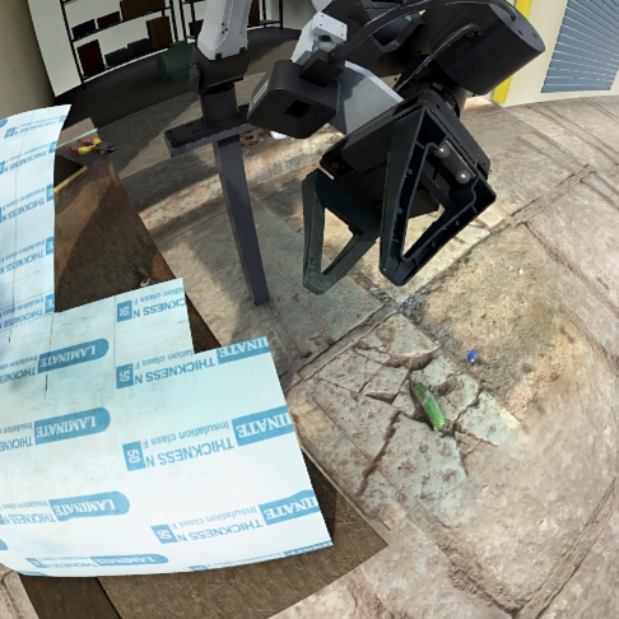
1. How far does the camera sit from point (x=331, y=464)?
It's roughly 69.4 cm from the lens.
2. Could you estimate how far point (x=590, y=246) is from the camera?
Looks like 101.9 cm.
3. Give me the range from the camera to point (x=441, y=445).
The camera is 69.4 cm from point (x=441, y=445).
